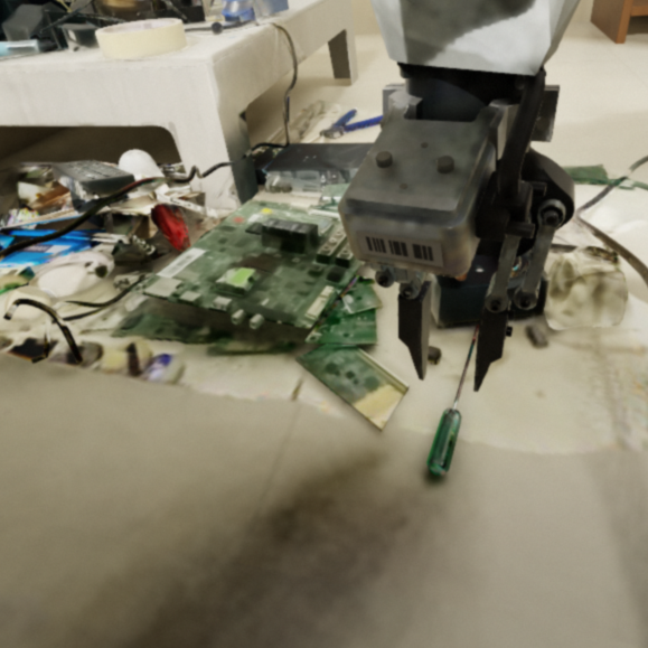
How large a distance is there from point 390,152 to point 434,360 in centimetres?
21.3

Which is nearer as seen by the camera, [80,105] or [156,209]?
[156,209]

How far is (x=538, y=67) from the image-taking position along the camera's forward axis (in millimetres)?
133

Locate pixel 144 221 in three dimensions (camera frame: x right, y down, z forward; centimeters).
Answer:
(-18.5, -10.8, 51.9)

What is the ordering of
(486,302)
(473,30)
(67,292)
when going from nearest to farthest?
(473,30) < (486,302) < (67,292)

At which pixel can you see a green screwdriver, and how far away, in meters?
(439, 447), 0.279 meters

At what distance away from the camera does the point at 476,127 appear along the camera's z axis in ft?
0.50

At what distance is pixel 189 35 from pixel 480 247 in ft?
1.81

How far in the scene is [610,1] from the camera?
1149mm

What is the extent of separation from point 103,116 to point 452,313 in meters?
0.45

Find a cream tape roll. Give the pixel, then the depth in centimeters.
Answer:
(147, 34), 48.6 centimeters

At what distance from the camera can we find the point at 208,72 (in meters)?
0.48

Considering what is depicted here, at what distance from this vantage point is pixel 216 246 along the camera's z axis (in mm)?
450

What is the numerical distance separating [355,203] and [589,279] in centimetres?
28.8

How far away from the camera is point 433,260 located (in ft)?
0.50

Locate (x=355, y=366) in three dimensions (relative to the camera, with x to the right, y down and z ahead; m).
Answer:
(0.022, 0.029, 0.349)

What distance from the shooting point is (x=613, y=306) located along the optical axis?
0.36 m

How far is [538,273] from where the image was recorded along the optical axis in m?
0.20

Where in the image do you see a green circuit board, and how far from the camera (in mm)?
[253,249], 446 mm

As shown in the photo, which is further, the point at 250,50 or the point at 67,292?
the point at 250,50
